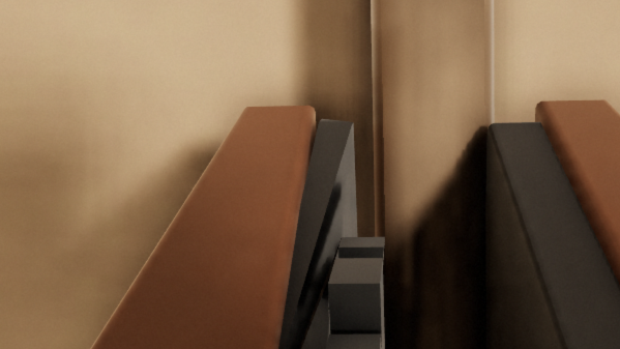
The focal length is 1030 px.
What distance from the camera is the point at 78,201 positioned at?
0.261 feet

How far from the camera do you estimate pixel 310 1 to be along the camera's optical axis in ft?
0.247

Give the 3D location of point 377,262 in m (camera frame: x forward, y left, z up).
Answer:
(0.043, -0.003, -0.004)

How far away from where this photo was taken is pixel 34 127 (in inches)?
3.09

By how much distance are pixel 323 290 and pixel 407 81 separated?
0.85 inches

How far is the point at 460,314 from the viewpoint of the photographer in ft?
0.202

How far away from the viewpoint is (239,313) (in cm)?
3.8

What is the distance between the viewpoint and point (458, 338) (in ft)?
0.203

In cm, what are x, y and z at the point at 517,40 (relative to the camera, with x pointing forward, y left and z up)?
(7.5, -1.5, 1.0)

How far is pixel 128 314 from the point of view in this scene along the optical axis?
3.8 centimetres

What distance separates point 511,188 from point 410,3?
14 mm

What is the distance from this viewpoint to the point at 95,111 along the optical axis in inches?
3.07

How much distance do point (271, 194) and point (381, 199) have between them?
0.016m

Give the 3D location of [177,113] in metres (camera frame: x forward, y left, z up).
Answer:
(0.078, 0.010, 0.005)

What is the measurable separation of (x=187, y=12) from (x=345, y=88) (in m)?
0.013

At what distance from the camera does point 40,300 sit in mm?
81
